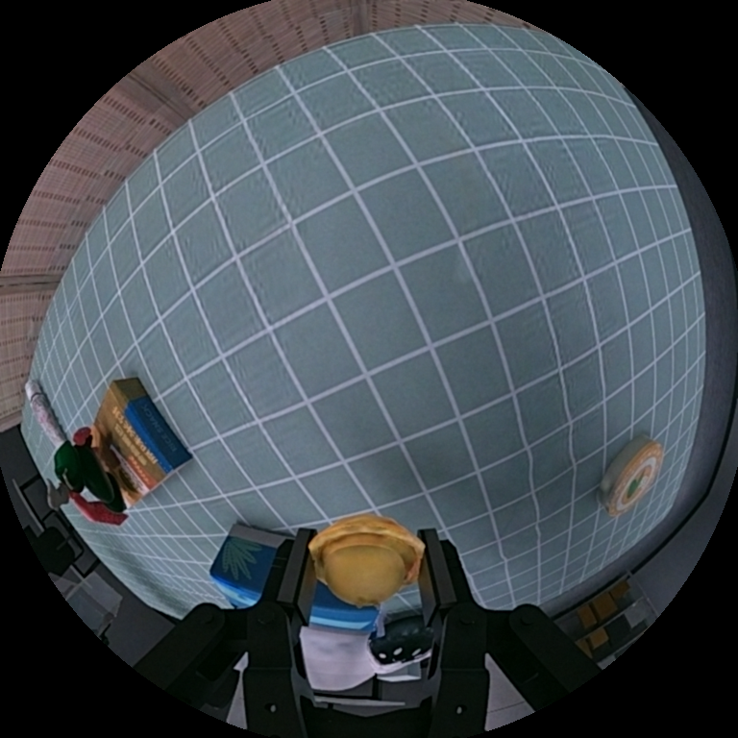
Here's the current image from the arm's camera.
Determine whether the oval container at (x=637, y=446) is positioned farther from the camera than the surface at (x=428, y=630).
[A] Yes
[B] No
B

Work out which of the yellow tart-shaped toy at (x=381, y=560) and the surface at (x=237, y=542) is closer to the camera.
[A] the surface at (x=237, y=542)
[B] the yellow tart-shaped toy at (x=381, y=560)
B

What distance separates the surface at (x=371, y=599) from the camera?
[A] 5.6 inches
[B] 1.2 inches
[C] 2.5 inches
C

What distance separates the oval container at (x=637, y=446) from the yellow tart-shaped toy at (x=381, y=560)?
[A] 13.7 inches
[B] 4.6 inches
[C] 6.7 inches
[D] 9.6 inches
D

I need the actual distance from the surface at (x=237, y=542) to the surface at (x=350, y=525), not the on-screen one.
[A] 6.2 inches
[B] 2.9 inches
A

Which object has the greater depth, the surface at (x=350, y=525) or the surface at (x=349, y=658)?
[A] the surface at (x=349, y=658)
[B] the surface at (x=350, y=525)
A

